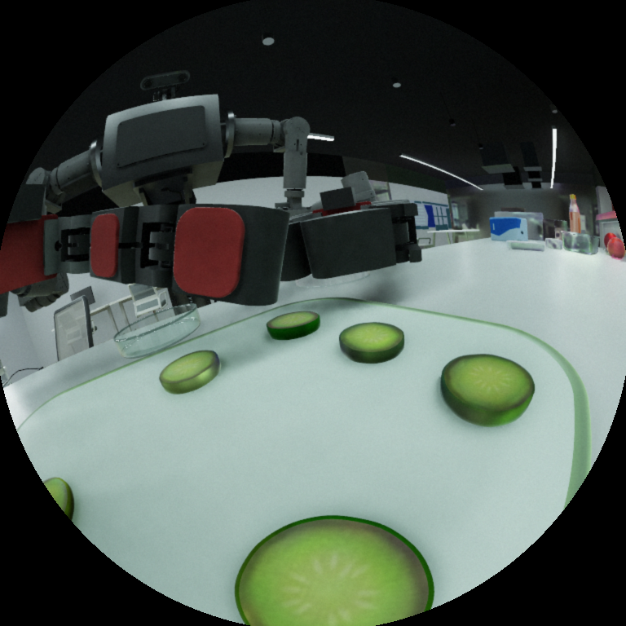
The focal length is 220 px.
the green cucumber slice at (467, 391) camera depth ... 49 millimetres.
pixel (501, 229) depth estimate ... 618 millimetres.
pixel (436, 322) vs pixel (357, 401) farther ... Pixel (436, 322).
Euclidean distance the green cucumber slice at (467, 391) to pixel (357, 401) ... 34 millimetres.
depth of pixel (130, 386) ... 89 millimetres.
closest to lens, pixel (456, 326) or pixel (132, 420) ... Pixel (132, 420).
